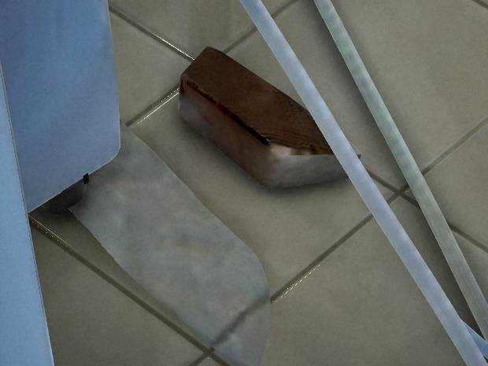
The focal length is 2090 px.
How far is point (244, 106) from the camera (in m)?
0.854
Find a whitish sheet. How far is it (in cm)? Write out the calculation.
Position in the image: (131, 213)
Edges: (143, 287), (215, 216)
Size in pixels = sqrt((215 - 143)**2 + (287 - 216)**2) = 101 px
True size ~ 4.2 cm
Distance = focal length * true size / size in pixels = 2090 * 4.2 / 101 = 86.9 cm
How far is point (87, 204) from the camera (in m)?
0.840
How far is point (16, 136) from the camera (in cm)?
78.8
